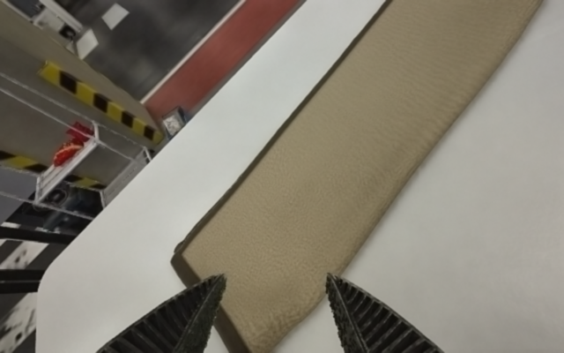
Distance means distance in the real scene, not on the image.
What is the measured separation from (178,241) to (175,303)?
212 millimetres

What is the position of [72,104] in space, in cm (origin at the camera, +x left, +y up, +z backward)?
(140.2, 48.1, -139.6)

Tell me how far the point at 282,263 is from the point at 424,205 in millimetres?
142

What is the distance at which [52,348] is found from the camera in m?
0.288

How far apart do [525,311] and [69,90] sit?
2.043 m

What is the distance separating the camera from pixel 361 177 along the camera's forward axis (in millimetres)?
211

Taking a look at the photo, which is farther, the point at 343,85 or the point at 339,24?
the point at 339,24

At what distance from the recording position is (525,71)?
0.196 meters

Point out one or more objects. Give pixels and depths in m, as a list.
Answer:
- snack bag (70,151): 1.334 m
- rack (43,189): 1.335 m
- open-top container (178,108): 1.783 m

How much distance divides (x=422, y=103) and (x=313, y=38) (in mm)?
212

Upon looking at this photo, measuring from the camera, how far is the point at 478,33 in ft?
0.737

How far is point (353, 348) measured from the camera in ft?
0.255

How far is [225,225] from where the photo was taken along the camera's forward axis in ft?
0.831

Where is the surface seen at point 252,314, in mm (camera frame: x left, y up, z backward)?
(28, -131, -198)

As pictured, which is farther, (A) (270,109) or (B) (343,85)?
(A) (270,109)

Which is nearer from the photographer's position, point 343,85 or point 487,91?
point 487,91

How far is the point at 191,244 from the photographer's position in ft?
0.856

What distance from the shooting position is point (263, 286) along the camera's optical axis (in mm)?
206
